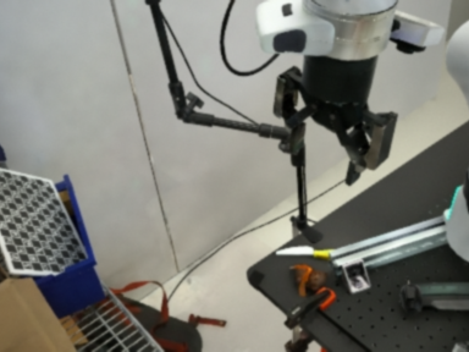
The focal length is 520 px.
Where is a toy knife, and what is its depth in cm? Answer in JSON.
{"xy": [287, 252], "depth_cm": 104.1}
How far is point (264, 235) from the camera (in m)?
2.175
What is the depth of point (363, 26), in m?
0.468
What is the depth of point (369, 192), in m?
1.165
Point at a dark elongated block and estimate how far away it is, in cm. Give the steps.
Location: (420, 291)
Edges: (445, 282), (445, 310)
Size in the image = 310 − 282 = 28 px
Physical size ≈ 4.9 cm
Depth = focal length × physical size ÷ size in the image = 520 × 4.9 ÷ 28 = 91.0 cm
